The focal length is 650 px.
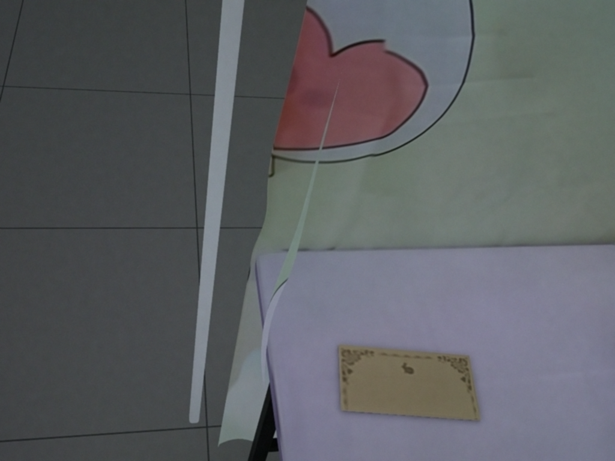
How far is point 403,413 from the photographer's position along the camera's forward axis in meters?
0.798

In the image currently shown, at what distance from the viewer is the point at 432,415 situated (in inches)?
31.61

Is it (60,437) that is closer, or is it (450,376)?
(450,376)

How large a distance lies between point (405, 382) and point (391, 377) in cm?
1.8

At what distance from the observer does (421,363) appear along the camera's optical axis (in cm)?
84.7

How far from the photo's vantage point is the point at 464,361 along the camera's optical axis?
861 mm

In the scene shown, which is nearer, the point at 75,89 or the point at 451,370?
the point at 451,370

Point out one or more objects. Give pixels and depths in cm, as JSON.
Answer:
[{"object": "tan rectangular paper", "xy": [391, 372], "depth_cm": 83.1}]

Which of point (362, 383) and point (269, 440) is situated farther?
point (269, 440)

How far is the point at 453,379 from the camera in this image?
33.07 inches

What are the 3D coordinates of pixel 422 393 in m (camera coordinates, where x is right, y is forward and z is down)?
(0.145, 0.819, 0.206)

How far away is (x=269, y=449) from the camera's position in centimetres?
134.1

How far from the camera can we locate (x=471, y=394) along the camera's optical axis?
0.830 metres

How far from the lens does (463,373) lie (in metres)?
0.849

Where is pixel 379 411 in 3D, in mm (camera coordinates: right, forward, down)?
(88, 794, 221)

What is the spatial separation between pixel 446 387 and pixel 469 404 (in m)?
0.035

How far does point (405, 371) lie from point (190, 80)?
5.626 feet

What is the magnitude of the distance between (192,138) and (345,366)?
143.2 cm
